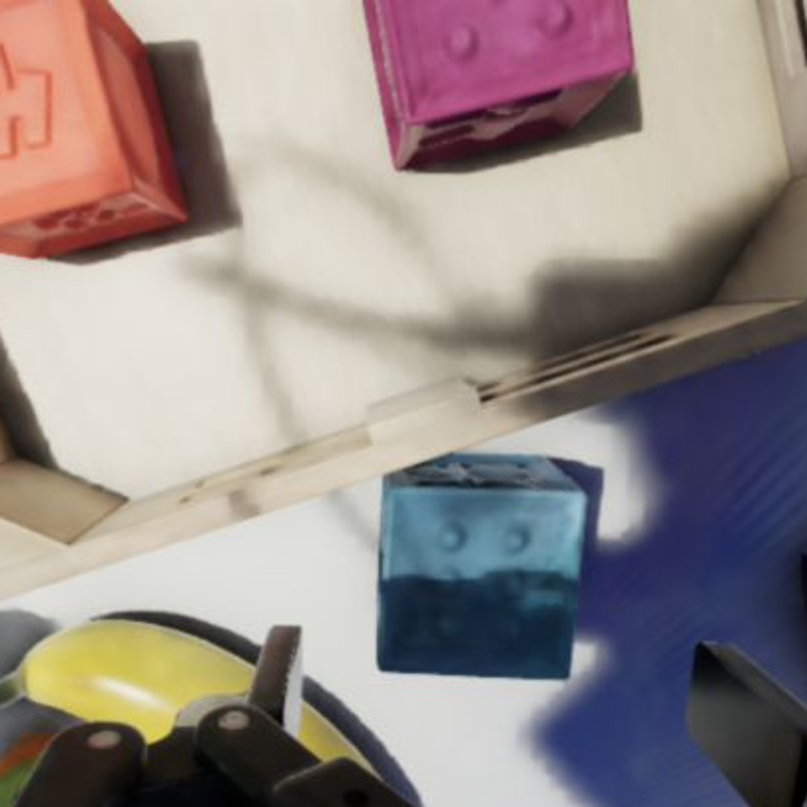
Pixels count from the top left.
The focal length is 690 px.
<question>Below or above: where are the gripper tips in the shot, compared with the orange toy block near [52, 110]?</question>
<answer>below</answer>
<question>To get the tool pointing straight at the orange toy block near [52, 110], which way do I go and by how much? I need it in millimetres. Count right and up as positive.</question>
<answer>-105, 126</answer>
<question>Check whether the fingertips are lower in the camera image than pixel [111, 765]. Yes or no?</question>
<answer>no</answer>
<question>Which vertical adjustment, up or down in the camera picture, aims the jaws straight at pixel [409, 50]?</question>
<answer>up</answer>
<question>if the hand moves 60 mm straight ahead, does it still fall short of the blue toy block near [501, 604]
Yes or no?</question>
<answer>no</answer>
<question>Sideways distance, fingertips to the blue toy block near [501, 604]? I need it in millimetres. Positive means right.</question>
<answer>9</answer>
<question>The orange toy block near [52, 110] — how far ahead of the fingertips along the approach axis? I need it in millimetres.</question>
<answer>26</answer>
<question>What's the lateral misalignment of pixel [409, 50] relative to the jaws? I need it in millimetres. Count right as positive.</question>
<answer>-19</answer>
